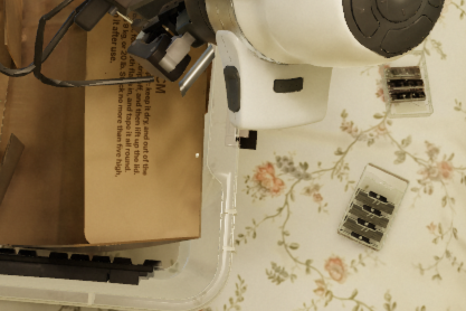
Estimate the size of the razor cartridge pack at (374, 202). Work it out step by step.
Actual span: about 7.9 cm
Opposite edges: (357, 243), (388, 170)
Span in the image = sqrt((388 - 357)^2 + (243 - 170)^2) = 79 px
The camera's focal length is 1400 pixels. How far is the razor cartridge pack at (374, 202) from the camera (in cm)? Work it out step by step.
Depth = focal length * actual span / span in the image = 1400 * 7.9 / 79 = 140.0 cm
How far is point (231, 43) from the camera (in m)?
0.89
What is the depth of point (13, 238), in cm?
136.0
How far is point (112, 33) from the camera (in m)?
1.16
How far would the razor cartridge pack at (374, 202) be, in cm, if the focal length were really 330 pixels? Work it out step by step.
Depth = focal length * actual span / span in the image = 330 * 7.9 / 79 = 33.0 cm
